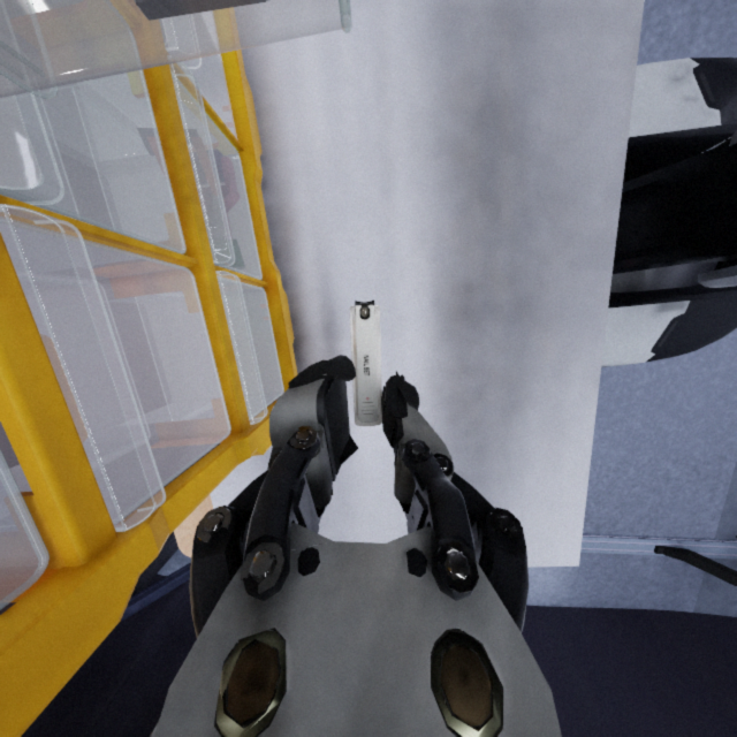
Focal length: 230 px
Estimate the camera's range to the cream white nail clipper near column 367, row 394. No need to be exact. Approx. 12 centimetres
depth check: the surface at column 606, row 479 vs the surface at column 498, row 430, which is farther The surface at column 606, row 479
For this image, determine the depth of the surface at column 158, row 684. No need to be exact. Approx. 84 centimetres
